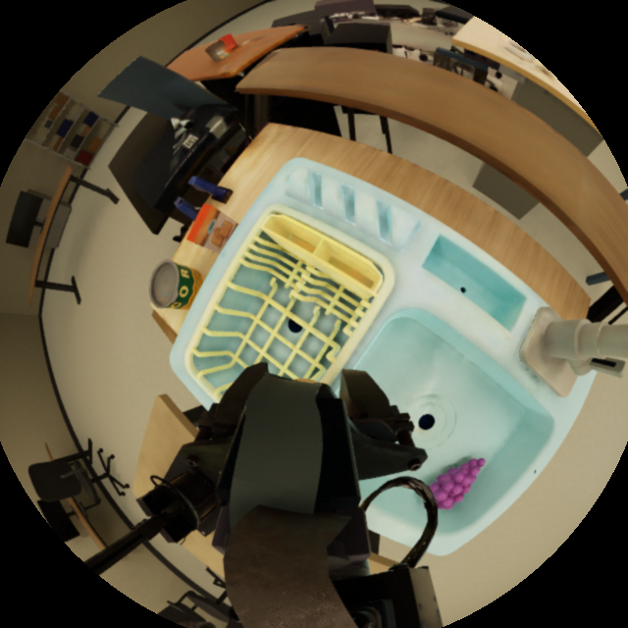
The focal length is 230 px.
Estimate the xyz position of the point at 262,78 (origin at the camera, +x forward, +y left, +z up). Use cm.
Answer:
(20.5, 7.3, 33.4)

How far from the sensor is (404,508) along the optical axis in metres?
0.163

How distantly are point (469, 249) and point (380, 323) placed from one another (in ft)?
0.305

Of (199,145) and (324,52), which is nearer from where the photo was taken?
(324,52)

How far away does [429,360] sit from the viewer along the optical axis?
20.5 centimetres

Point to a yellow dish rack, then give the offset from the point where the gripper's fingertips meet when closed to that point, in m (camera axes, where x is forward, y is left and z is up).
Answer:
(296,240), offset (0.087, 0.011, 0.113)

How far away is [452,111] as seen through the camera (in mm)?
140

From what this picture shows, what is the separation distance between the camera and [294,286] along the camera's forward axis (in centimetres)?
22.2

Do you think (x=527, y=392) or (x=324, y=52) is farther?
(x=324, y=52)

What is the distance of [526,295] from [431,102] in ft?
0.680

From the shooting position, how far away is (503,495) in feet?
0.396

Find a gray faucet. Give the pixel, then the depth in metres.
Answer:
(576, 339), 0.081 metres

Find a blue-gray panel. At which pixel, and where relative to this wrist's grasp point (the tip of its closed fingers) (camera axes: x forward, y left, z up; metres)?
(174,102), offset (0.270, 0.420, 0.684)

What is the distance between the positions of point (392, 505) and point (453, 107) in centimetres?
40.1

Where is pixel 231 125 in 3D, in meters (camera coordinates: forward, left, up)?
(0.431, 0.211, 0.480)

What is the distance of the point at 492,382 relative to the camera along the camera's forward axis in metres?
0.184

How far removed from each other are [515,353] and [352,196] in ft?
0.602

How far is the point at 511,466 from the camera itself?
138mm

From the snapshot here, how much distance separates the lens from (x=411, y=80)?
0.496 ft

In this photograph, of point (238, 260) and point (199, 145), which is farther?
point (199, 145)
